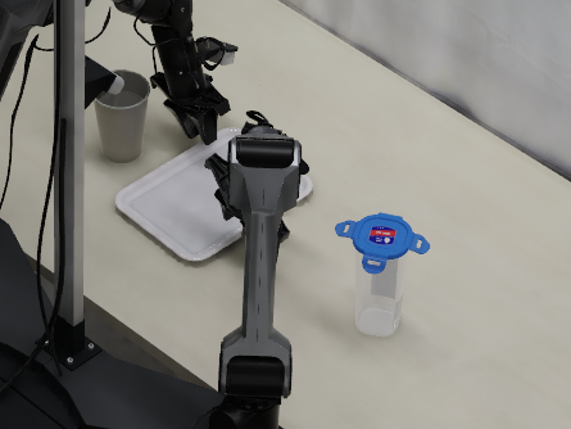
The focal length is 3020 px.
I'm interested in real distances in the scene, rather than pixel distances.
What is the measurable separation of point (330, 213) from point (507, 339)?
359 mm

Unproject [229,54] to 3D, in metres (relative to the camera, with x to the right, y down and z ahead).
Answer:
(-0.085, -0.240, 4.524)

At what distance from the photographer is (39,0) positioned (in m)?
4.203

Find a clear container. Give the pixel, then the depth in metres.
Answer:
[377, 301], 4.252 metres

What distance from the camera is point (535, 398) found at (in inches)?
166.31

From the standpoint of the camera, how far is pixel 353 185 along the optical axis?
453.7cm

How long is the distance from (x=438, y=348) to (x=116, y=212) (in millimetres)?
543

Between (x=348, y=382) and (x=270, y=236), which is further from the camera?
(x=348, y=382)

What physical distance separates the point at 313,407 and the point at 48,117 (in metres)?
0.724

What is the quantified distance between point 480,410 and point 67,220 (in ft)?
2.118

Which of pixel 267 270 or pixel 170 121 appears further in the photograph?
pixel 170 121

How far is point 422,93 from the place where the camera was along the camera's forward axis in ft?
15.398

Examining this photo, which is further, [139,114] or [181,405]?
[139,114]

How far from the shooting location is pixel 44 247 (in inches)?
174.31

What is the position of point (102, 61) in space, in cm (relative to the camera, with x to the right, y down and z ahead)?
(-28.8, -24.1, 473.5)

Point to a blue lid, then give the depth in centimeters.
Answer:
(381,230), 421.7 centimeters

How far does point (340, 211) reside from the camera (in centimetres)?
449.5

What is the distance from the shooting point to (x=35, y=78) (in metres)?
4.701

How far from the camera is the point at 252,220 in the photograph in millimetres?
3929
